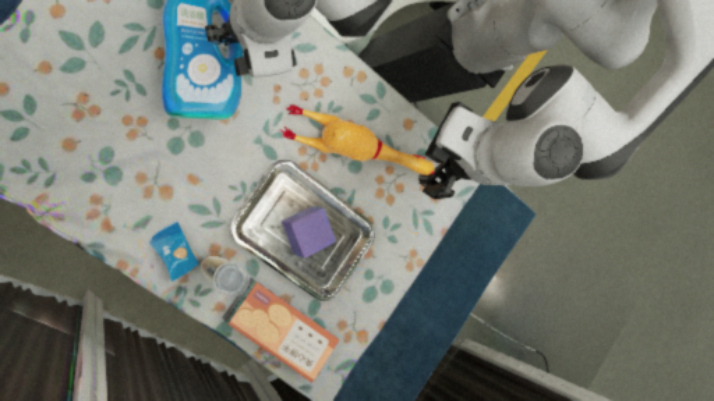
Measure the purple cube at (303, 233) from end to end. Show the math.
Physical size ~ 9.0 cm
Opposite edges: (288, 241), (329, 221)
Size in the image = sqrt((329 - 288)**2 + (241 - 221)**2) = 46 px
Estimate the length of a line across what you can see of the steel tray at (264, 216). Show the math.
Physical size ~ 25.3 cm
Opposite edges: (251, 192), (355, 267)
Size in the image = sqrt((355 - 251)**2 + (267 - 192)**2) = 128 px
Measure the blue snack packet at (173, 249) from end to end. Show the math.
Physical size ~ 9.0 cm
Opposite edges: (161, 229), (187, 272)
Size in the image = sqrt((187 - 161)**2 + (272 - 229)**2) = 50 px
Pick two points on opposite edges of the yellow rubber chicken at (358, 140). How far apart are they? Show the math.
Physical size ~ 6.7 cm
Opposite edges: (353, 159), (363, 126)
Size in the image = sqrt((363 - 353)**2 + (159 - 126)**2) = 34 px
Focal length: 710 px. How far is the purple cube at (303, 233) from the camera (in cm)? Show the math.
Distance = focal length * physical size / size in the image = 710 * 9.0 / 46 = 138.9 cm
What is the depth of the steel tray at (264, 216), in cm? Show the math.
Distance = focal length * physical size / size in the image = 710 * 25.3 / 128 = 140.3 cm
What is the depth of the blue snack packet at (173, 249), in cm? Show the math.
Distance = focal length * physical size / size in the image = 710 * 9.0 / 50 = 127.8 cm
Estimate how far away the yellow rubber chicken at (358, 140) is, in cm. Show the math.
Distance = focal length * physical size / size in the image = 710 * 6.7 / 34 = 139.9 cm
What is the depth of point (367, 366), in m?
1.432
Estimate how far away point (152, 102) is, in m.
1.261
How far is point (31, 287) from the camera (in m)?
1.736
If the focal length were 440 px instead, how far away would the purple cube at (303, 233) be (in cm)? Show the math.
Distance = focal length * physical size / size in the image = 440 * 9.0 / 46 = 86.1 cm
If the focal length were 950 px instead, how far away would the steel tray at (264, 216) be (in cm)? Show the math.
Distance = focal length * physical size / size in the image = 950 * 25.3 / 128 = 187.8 cm
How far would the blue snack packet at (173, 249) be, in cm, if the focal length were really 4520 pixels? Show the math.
Distance = focal length * physical size / size in the image = 4520 * 9.0 / 50 = 813.6 cm
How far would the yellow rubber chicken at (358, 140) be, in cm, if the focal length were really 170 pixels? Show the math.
Distance = focal length * physical size / size in the image = 170 * 6.7 / 34 = 33.5 cm
